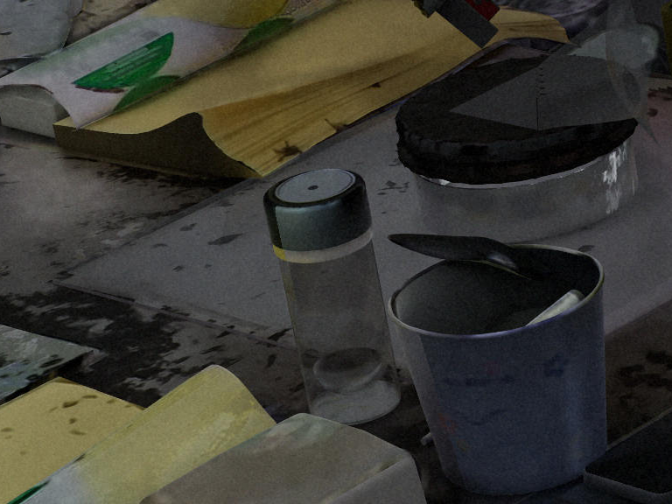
The camera is separated from point (x=547, y=134) by 2.77 m.
The camera is separated from point (x=598, y=264) by 2.40 m.
The camera is separated from the blue cup at (x=521, y=402) by 2.36 m.
